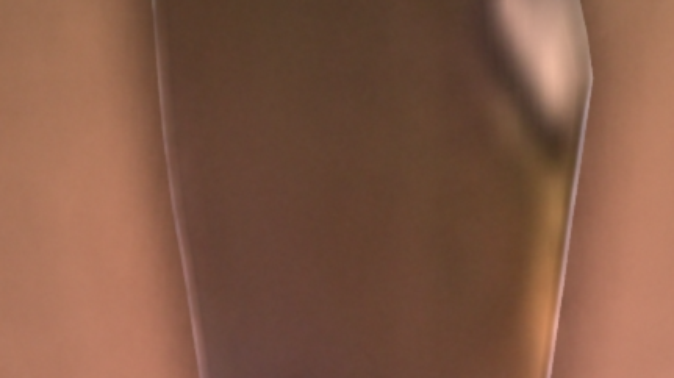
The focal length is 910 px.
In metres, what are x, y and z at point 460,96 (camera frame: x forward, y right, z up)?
(0.177, 0.024, 0.018)

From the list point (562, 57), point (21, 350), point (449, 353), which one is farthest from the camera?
point (21, 350)

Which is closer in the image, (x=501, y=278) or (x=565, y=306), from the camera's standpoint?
(x=501, y=278)

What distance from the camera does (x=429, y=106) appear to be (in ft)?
0.59

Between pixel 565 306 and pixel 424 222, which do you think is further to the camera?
pixel 565 306

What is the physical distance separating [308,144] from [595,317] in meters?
0.09

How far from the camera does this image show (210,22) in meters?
0.17

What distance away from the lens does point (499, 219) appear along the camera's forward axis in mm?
187

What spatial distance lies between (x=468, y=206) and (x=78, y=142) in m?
0.09

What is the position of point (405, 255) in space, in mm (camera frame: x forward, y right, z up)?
(192, 15, -14)

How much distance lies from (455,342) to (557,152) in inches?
1.93

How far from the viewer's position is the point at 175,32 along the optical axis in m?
0.17

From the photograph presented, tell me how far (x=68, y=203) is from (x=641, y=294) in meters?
0.14

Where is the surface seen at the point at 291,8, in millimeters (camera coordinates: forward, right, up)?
(171, -8, 34)

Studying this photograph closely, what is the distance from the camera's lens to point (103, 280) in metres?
0.22

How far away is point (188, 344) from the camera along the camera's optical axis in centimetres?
22.4

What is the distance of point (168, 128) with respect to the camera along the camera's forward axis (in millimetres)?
184

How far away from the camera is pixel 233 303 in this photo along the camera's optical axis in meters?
0.20

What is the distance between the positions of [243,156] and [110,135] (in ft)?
0.12

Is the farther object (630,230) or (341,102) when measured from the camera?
(630,230)

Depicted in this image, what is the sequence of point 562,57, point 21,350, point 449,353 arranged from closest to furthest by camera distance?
point 562,57
point 449,353
point 21,350

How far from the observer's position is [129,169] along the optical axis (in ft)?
0.67

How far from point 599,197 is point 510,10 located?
0.192 ft
